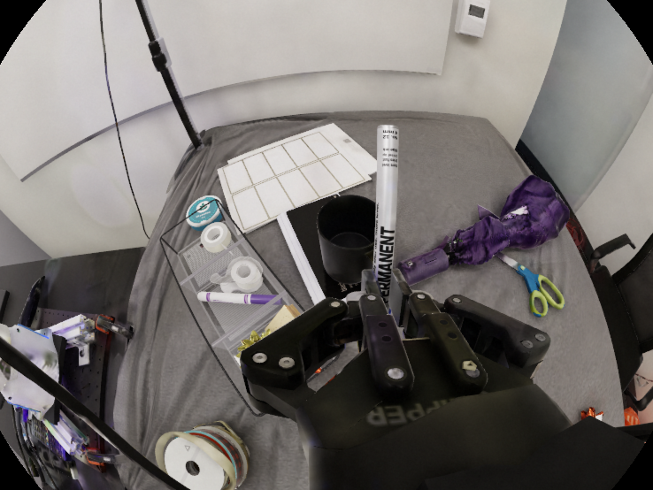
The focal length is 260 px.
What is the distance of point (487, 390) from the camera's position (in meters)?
0.062

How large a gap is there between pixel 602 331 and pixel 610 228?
1379 mm

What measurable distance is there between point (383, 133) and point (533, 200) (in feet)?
1.387

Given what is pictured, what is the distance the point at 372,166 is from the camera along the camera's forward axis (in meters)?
0.524

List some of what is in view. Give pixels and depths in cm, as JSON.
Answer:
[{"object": "purple umbrella", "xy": [547, 215], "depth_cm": 35.1}, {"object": "marker", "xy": [384, 155], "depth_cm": 13.8}, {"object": "white label sheets", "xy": [296, 169], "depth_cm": 52.5}, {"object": "white tape roll", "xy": [241, 274], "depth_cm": 37.1}]

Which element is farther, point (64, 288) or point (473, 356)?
point (64, 288)

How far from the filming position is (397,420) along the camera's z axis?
5.7cm

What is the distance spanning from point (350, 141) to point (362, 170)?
0.115 meters

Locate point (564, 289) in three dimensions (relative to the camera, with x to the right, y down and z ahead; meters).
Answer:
(0.462, 0.085, 0.343)

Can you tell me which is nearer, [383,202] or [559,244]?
[383,202]

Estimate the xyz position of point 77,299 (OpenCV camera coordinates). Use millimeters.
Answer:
(-563, 121, 379)

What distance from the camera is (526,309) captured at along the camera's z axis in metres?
0.335

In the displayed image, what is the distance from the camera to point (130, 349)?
0.312 m

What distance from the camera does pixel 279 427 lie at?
273 millimetres

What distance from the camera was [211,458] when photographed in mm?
197

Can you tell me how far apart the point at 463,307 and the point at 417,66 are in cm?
69.2

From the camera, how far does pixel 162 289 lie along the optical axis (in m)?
0.388
